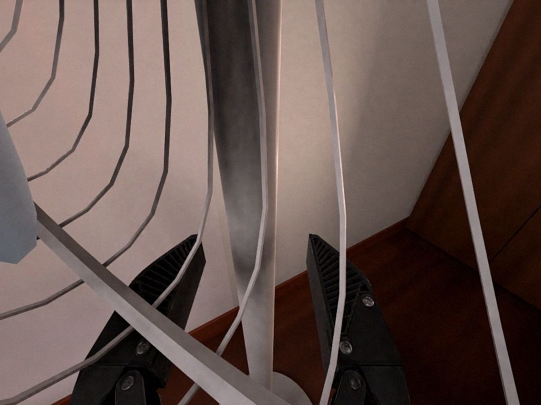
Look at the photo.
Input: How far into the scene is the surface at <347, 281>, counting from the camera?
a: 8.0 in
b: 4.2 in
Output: b
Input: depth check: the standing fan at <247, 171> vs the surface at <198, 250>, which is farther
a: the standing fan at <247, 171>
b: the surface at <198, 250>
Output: b
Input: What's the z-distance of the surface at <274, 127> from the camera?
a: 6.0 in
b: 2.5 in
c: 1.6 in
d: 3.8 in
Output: d
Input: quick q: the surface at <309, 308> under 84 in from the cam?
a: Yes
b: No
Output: a
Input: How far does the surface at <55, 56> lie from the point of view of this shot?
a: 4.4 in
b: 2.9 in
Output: a
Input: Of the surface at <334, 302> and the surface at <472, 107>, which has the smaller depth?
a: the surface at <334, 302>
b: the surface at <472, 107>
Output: a
